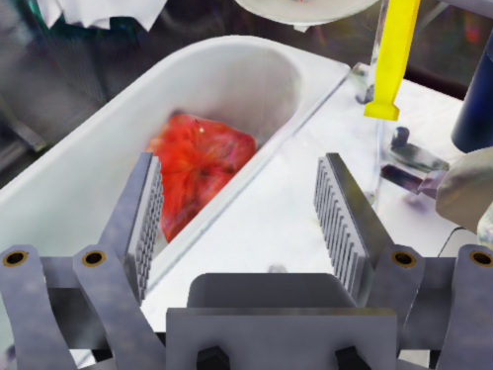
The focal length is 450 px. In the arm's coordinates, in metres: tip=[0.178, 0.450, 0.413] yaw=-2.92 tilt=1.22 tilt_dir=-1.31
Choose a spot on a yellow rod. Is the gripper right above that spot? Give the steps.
Yellow rod: at (397, 30)
Spot straight below the gripper: below the image
Error right in the image ≈ 0.067 m
Error up in the image ≈ 0.044 m
Image right, in the arm's axes = (cos(yaw), sin(yaw)) = (cos(-2.92), sin(-2.92)) = (-0.976, -0.220)
Image up, in the arm's axes = (-sin(yaw), cos(yaw)) = (0.220, -0.976)
Move = error right × image right + error up × image up = 0.067 × (-0.976, -0.220) + 0.044 × (0.220, -0.976) = (-0.056, -0.058) m
Goal = tip + move = (0.178, 0.450) + (-0.056, -0.058) = (0.122, 0.392) m
Length of the move = √((-0.056)² + (-0.058)²) = 0.081 m
Lined up (within 0.02 m)? 0.081 ≥ 0.02, so no
